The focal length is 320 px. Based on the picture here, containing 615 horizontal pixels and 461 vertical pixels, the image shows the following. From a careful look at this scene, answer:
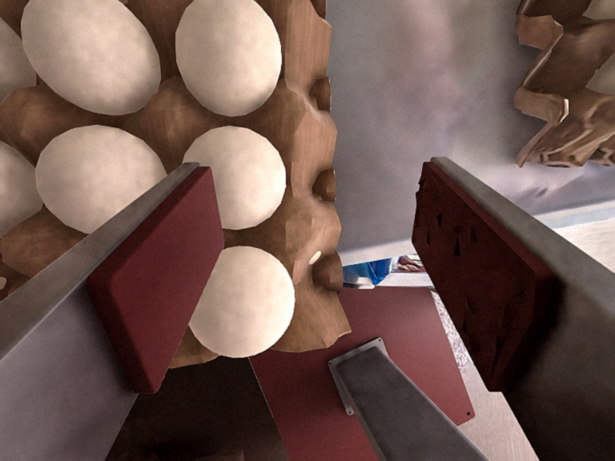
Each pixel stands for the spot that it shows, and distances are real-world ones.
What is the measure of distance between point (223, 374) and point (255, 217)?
122.9 cm

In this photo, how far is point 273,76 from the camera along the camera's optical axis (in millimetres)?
127

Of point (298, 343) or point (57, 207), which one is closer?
point (57, 207)

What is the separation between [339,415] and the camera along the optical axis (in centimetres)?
94.8

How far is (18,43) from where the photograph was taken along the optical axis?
0.397 ft

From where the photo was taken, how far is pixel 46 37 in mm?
101

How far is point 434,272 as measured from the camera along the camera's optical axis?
0.065 meters

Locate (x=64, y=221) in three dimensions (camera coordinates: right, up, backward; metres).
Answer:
(-0.084, 0.003, -0.111)

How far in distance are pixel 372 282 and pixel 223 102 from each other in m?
0.541

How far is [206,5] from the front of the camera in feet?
0.358

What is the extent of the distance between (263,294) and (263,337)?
1.5 cm

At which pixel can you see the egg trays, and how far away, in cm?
(323, 271), 16.9 cm

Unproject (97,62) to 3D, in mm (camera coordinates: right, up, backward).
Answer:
(-70, 56, -107)

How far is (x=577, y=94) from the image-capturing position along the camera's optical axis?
220 millimetres

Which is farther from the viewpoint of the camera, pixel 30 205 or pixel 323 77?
pixel 323 77

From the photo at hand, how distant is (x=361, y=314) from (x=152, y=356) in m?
0.953

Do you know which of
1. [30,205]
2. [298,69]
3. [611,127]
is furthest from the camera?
[611,127]

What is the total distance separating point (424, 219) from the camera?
7.1 centimetres
